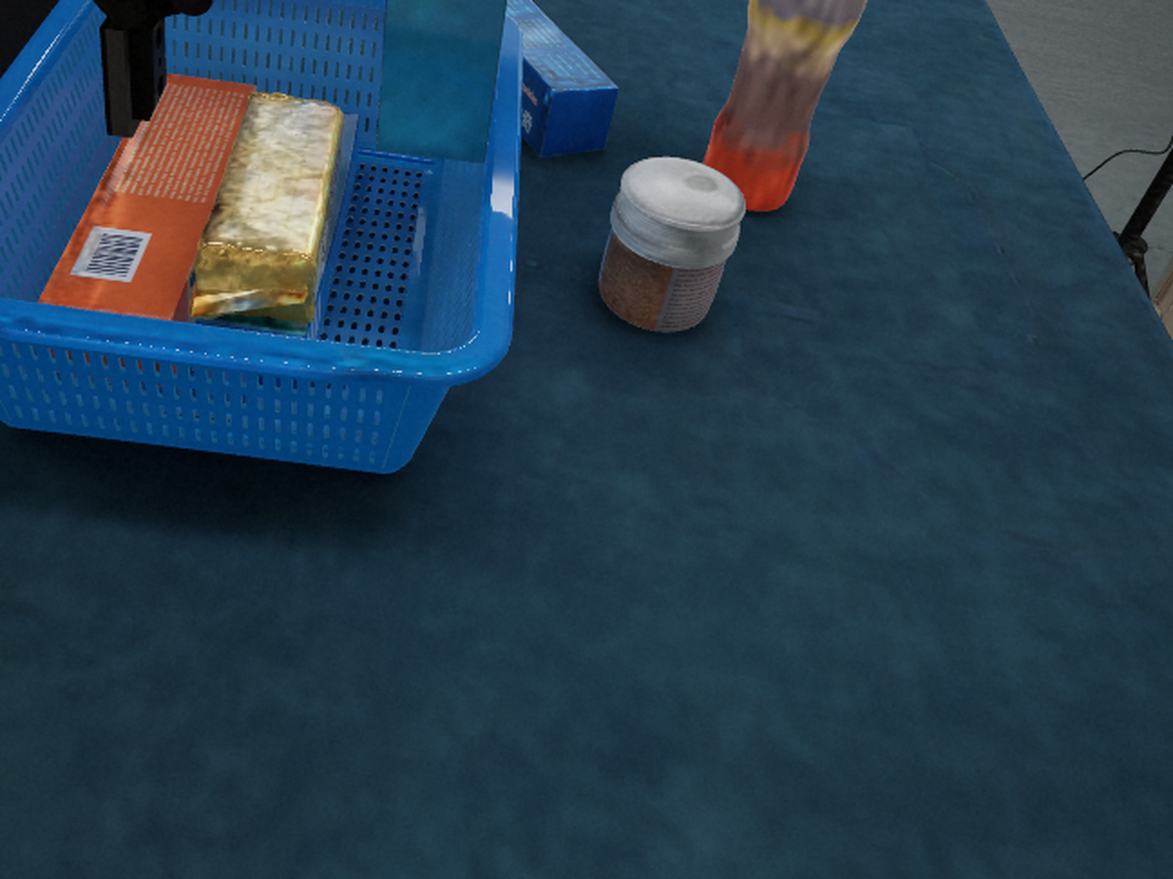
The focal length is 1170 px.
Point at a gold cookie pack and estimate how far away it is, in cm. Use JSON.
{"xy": [267, 165], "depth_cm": 60.4}
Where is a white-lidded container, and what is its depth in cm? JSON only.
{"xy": [685, 290], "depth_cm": 65.8}
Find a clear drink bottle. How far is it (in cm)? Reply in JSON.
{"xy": [786, 9], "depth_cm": 69.8}
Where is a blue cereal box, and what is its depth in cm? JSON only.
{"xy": [438, 107], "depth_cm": 55.2}
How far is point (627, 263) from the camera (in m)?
0.662
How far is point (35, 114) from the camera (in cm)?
61.2
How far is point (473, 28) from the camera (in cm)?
52.6
